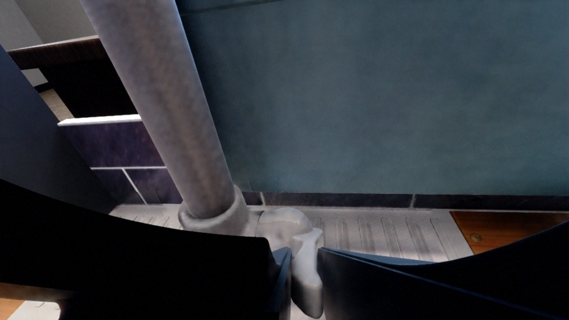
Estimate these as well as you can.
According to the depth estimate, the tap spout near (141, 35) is 7 centimetres from the camera.
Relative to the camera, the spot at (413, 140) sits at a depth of 11 centimetres.
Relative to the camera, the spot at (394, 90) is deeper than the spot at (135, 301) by 8 centimetres.
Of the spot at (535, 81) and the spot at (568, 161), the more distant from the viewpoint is the spot at (568, 161).
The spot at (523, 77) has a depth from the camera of 9 centimetres.
